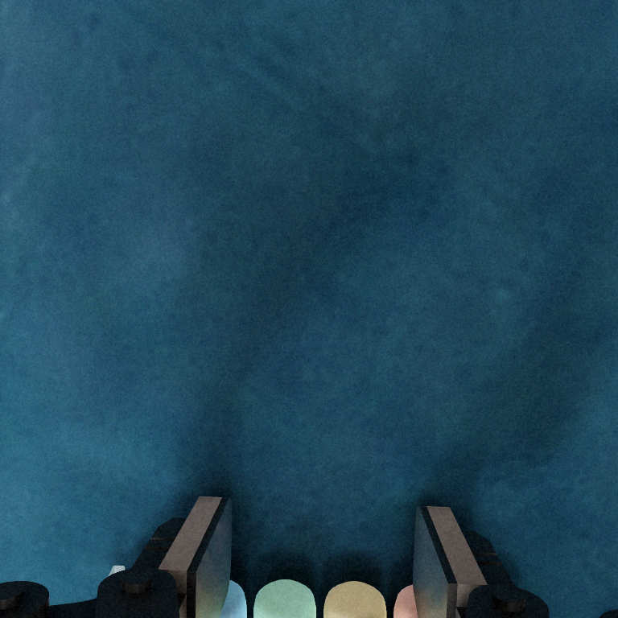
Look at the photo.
The point at <438, 224> closer than 20 cm to the lens? Reply YES or NO.
Answer:
YES
The point at <603, 603> — depth?
Answer:
15.7 cm
Depth estimate for the point at <306, 233>, please.
Answer:
13.3 cm
